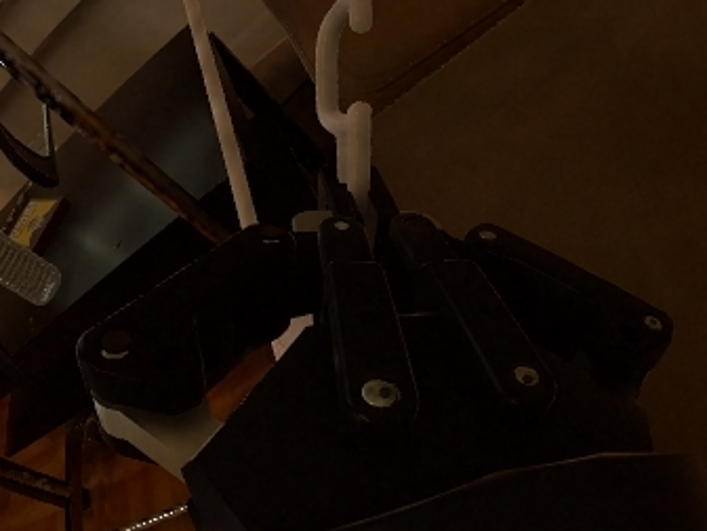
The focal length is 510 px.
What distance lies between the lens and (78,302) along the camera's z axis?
1.826ft

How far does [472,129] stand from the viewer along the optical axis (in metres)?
0.355

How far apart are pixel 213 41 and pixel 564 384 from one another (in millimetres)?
956

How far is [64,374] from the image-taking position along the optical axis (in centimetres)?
90.0

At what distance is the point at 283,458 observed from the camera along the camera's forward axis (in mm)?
70

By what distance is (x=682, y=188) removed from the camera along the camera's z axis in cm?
24.7

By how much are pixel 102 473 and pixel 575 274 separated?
3.953 feet

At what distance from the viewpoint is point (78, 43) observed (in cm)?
111.7

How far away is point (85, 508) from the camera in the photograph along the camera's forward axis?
978mm

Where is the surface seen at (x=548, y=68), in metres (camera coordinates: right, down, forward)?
(0.150, -0.139, 0.339)

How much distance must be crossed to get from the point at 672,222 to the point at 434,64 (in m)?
0.269

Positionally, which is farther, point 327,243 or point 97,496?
point 97,496

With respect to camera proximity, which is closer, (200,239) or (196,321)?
(196,321)

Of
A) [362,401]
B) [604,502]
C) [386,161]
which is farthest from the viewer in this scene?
[386,161]

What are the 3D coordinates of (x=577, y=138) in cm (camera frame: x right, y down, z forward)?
(14.7, -7.6, 29.9)

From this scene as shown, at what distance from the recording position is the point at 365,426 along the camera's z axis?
72mm

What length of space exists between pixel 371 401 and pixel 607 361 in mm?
57

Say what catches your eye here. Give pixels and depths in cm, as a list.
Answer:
- water bottle (45,274): 57.1 cm
- black hanger (45,167): 25.6 cm
- clothing rack (118,146): 40.8 cm
